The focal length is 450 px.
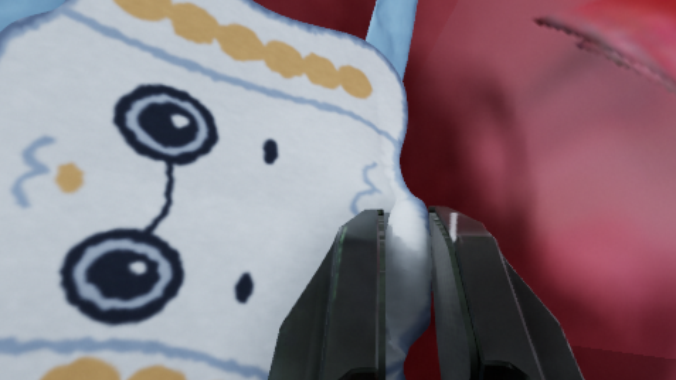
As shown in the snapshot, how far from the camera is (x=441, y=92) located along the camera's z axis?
265 millimetres

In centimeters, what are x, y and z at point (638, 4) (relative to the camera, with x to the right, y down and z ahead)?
(12.3, -7.6, 16.9)

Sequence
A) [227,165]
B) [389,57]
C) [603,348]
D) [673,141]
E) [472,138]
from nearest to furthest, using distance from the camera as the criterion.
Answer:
[227,165] → [389,57] → [673,141] → [603,348] → [472,138]

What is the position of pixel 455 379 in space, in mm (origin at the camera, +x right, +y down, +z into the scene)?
(18, 29, 68)

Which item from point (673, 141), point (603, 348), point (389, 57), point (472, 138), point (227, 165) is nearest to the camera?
point (227, 165)

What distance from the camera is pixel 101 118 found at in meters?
0.085

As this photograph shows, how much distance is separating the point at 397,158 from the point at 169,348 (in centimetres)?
6.7

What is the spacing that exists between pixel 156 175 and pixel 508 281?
67 millimetres

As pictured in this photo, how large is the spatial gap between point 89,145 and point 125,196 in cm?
1.1

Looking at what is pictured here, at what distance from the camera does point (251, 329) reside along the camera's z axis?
9.0 centimetres

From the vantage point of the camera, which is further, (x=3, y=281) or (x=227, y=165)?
(x=227, y=165)

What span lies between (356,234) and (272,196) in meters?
0.026

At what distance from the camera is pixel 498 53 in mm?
224

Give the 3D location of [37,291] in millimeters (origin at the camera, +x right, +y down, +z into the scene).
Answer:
(-47, 16, 75)

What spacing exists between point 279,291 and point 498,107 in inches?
7.91

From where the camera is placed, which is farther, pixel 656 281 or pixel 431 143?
pixel 431 143

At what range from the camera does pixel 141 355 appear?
3.15 inches

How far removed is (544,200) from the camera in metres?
0.262

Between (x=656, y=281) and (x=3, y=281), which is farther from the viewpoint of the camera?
(x=656, y=281)

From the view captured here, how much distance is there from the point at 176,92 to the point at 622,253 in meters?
0.226

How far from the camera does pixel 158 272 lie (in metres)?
0.085

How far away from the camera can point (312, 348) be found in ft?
0.220

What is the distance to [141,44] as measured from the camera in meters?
0.091
